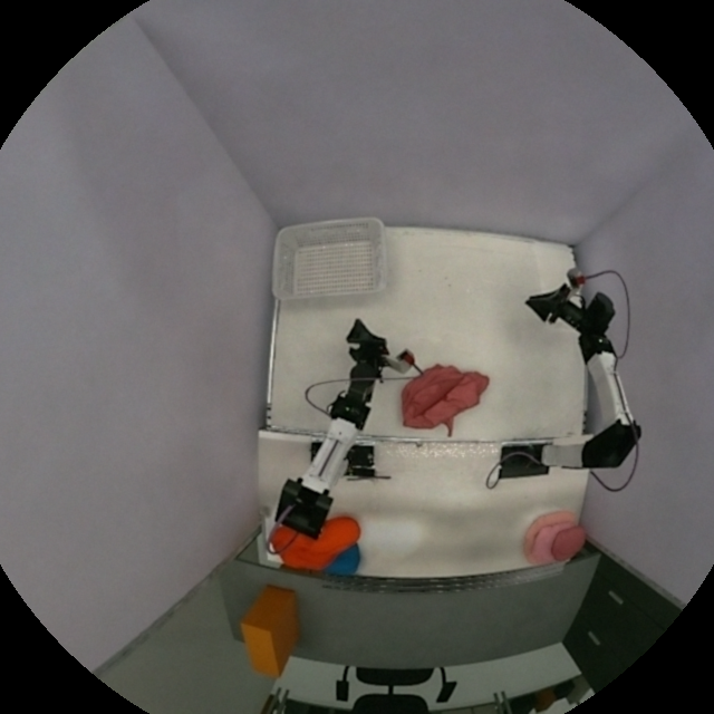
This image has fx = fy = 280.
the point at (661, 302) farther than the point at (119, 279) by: 11.7 centimeters
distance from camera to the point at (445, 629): 75.4 centimeters
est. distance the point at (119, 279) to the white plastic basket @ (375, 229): 74.6 centimeters
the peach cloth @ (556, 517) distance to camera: 72.0 centimeters
